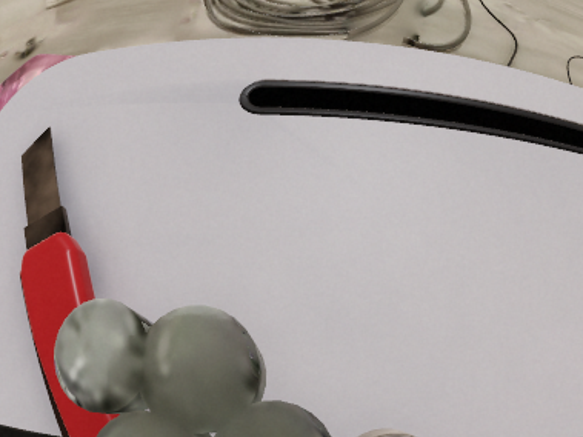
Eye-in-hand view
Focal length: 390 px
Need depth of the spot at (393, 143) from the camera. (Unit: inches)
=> 6.4 in.
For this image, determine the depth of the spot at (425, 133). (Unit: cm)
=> 16.6 cm.
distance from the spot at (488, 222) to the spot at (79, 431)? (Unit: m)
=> 0.175 m.
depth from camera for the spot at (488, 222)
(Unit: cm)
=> 14.8 cm.
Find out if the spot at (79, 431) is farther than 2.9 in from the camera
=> Yep.
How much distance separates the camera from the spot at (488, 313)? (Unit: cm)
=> 13.3 cm.
